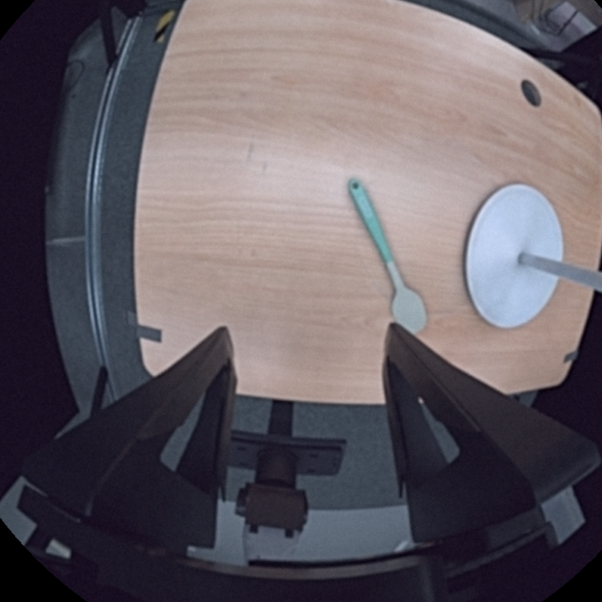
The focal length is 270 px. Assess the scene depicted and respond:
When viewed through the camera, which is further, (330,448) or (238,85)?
(330,448)

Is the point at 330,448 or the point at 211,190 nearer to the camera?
the point at 211,190

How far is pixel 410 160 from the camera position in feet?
0.886

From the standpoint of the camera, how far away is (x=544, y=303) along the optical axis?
307 millimetres

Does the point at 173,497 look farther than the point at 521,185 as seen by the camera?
No

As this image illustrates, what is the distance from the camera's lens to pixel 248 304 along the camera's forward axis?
1.066 feet

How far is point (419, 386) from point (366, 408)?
1.162 m

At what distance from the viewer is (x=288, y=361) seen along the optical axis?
13.65 inches

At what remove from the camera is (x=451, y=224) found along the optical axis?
0.291m

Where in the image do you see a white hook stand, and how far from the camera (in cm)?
(521,269), 29.3 cm

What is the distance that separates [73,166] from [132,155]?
1.196 feet

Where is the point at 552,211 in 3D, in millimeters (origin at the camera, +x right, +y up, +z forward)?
(374, 125, 265)

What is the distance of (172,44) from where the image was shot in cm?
22.1

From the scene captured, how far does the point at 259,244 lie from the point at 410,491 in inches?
10.97

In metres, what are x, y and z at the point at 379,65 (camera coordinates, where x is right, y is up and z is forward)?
(0.093, 0.286, 0.233)

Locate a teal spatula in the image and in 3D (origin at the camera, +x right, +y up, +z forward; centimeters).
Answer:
[405,305], at (12.8, -0.7, 31.7)

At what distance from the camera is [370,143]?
0.266 metres

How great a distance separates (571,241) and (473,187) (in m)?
0.241

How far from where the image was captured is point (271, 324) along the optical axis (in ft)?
1.088
